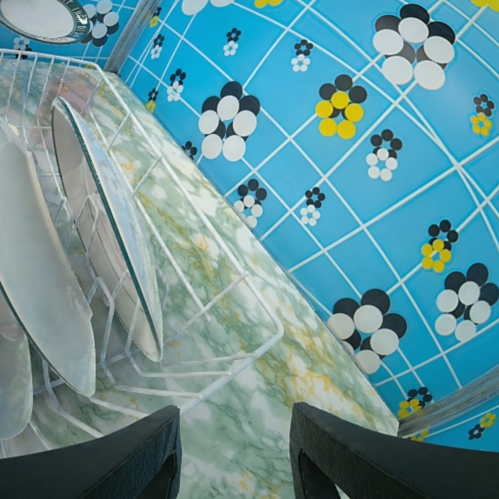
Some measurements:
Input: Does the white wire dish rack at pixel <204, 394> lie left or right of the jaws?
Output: Left
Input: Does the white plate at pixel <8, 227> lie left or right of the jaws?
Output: Left
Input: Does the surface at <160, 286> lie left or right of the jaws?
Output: Left
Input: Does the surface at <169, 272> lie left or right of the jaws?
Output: Left
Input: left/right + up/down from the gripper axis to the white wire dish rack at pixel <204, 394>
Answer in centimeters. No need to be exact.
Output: Left: 2 centimeters, down: 3 centimeters
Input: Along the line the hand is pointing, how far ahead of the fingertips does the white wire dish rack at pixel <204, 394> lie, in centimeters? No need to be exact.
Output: About 7 centimeters
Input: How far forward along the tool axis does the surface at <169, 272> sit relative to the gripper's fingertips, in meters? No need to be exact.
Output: About 0.28 meters
